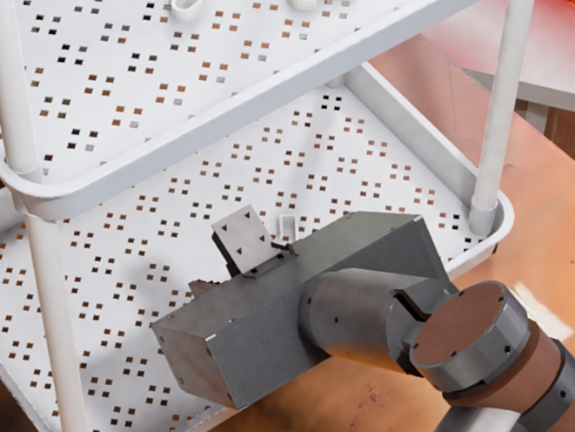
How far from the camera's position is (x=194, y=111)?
89.4 cm

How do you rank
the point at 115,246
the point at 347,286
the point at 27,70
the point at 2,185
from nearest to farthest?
the point at 347,286 → the point at 27,70 → the point at 115,246 → the point at 2,185

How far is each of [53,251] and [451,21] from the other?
856mm

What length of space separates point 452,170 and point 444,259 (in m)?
0.070

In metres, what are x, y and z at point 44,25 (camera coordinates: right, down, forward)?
(-0.136, -0.107, 0.931)

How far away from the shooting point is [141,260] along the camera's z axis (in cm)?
117.6

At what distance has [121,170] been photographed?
0.842 m

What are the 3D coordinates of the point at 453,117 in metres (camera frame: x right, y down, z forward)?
(0.131, -0.078, 1.318)

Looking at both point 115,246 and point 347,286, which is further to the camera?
point 115,246

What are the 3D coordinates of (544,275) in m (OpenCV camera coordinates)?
(0.189, 0.044, 1.225)

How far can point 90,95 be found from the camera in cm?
89.9

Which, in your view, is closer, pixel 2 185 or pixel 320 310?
pixel 320 310

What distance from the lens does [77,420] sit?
1.013 metres

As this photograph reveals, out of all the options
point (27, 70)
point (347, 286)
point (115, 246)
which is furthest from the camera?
point (115, 246)

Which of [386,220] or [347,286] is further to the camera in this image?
[386,220]

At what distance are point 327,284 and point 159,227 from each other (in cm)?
35.3

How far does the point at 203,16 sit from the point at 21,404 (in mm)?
293

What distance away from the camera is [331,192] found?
1217 mm

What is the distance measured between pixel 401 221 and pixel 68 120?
19.1 centimetres

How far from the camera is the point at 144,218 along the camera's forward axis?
1200 millimetres

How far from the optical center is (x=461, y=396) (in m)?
0.767

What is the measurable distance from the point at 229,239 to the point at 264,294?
2.63 inches

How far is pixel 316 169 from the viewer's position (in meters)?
1.230
